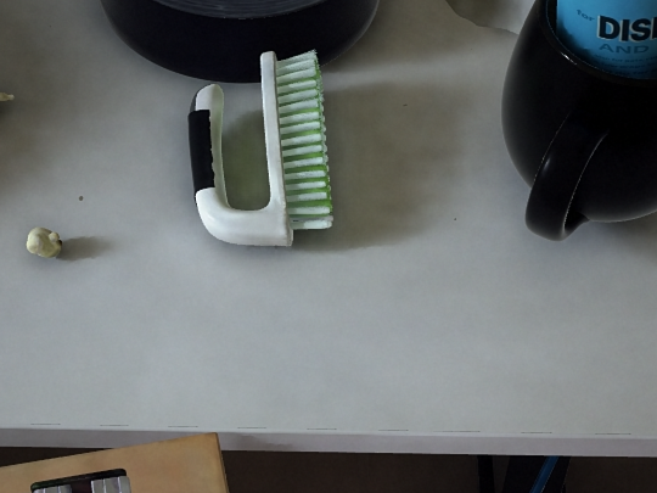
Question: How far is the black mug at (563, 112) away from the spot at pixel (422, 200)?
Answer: Roughly 103 mm.

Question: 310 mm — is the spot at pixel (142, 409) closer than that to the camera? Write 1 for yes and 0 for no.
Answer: 0

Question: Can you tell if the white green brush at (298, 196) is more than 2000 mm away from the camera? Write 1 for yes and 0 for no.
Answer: 0

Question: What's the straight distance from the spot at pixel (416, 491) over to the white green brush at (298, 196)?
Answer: Roughly 838 mm.

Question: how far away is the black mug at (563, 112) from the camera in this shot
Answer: Roughly 698 mm.

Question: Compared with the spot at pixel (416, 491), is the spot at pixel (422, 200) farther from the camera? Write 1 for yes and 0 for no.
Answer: 0

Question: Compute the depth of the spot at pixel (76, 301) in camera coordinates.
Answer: Roughly 728 mm.

